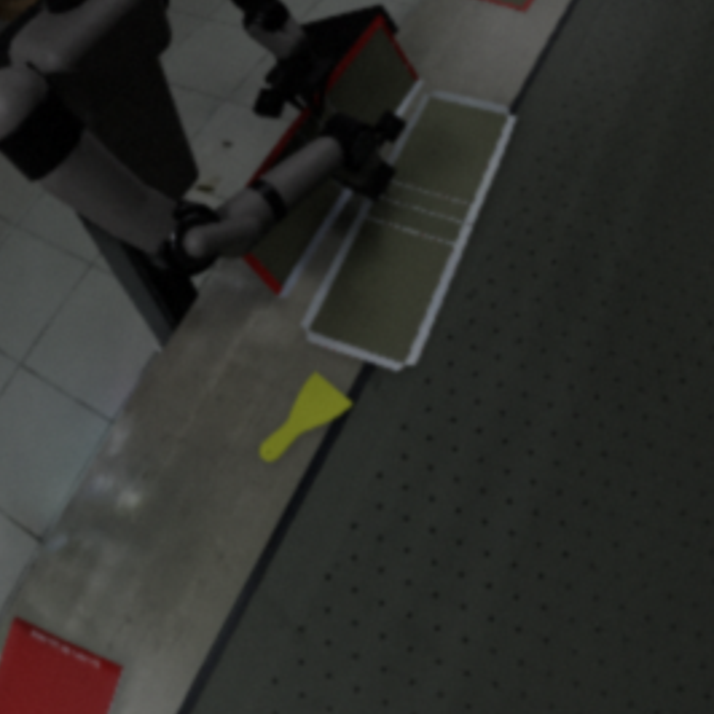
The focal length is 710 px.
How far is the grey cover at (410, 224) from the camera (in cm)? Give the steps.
Physical span ≈ 18.9 cm
Opposite edges: (362, 204), (463, 246)
Span in pixels = √((463 − 362)² + (246 − 204)²) = 109 px
Depth = focal length × physical span ÷ span in pixels = 710 × 18.9 ÷ 109 = 123.1 cm
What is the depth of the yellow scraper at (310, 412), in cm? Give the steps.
Physical span ≈ 14.4 cm
Opposite edges: (271, 461), (333, 386)
Span in pixels = √((333 − 271)² + (461 − 386)²) = 97 px
Depth = focal length × physical span ÷ span in pixels = 710 × 14.4 ÷ 97 = 105.4 cm
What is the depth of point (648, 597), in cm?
88.1
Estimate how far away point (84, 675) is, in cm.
78.4
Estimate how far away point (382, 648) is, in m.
0.84
